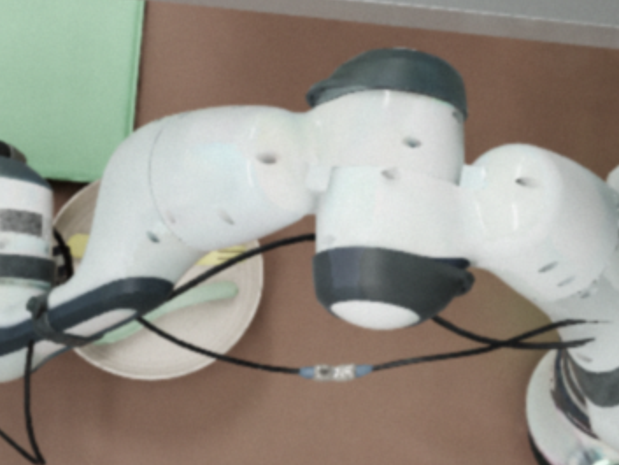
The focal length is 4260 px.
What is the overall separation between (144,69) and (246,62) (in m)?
0.094

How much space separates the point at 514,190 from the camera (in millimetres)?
3231

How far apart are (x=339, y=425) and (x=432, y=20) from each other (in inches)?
45.07

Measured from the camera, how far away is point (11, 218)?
11.317 ft

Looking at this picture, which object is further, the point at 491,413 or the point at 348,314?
the point at 491,413

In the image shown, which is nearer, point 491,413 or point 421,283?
point 421,283

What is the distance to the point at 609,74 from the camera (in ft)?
12.917

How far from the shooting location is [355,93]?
3244mm

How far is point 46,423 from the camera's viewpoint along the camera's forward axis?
3.796 meters

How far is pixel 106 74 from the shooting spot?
3.896 meters

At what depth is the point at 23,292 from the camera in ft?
11.300

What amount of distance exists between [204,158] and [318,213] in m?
0.097

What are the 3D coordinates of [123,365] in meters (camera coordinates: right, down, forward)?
(-0.165, 0.118, 3.776)

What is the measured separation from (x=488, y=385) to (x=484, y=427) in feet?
0.130

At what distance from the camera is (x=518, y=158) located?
10.644 feet

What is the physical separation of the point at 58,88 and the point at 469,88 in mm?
378

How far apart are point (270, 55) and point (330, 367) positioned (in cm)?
56.6

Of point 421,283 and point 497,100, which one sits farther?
point 497,100

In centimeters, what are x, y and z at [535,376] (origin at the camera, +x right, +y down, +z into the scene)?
(20.2, 12.8, 379.9)

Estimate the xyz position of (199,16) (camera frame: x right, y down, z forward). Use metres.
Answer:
(-0.102, -0.199, 3.925)

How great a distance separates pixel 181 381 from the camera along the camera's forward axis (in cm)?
381.7
